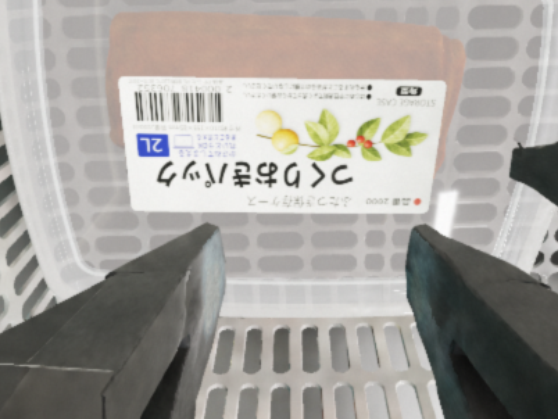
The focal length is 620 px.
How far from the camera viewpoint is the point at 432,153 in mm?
231

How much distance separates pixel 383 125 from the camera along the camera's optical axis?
226mm

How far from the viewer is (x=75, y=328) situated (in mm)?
74

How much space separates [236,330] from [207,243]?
9.25 inches

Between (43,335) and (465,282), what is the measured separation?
0.192 feet

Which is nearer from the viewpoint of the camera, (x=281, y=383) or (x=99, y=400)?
(x=99, y=400)

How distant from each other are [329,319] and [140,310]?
10.64 inches

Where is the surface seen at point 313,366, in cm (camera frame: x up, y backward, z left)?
(-9.7, -38.5, -2.1)

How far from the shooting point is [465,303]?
0.092 meters

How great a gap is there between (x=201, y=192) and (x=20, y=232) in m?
0.110

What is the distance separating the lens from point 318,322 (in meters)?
0.340

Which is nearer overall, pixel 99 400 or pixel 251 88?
pixel 99 400

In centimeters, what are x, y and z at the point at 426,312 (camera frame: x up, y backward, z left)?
(-1.8, -10.9, -2.6)

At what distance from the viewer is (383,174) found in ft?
0.769

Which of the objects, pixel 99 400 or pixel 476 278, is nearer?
pixel 99 400

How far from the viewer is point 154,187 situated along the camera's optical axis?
0.775ft

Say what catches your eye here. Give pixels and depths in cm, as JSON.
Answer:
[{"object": "grey shopping basket", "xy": [389, 380], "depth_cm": 30.4}]

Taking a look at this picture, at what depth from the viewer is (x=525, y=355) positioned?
73 millimetres
